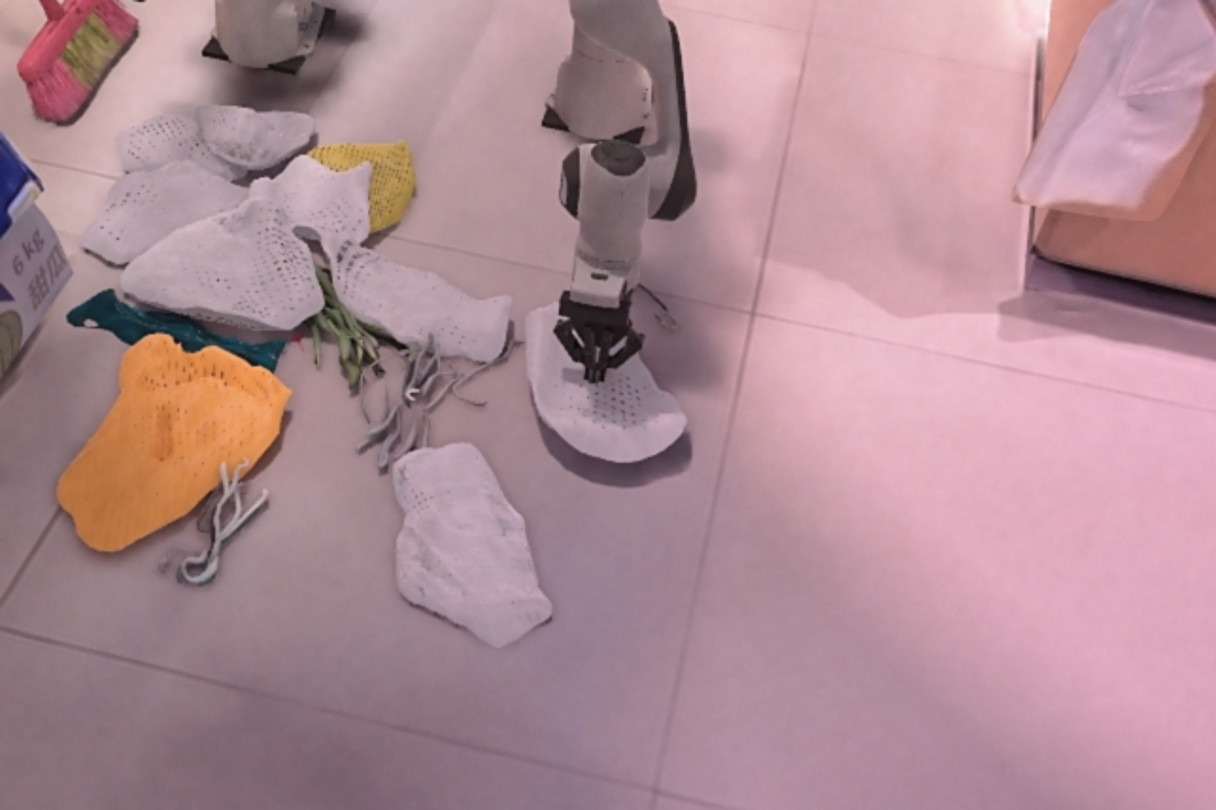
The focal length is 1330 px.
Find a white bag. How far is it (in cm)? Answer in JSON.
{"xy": [1139, 65], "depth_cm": 172.8}
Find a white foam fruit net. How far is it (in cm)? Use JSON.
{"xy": [639, 440], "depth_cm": 175.0}
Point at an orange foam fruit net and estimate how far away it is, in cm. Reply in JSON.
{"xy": [125, 499], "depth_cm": 163.2}
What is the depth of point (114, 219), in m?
1.976
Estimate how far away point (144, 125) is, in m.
2.124
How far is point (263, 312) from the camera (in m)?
1.867
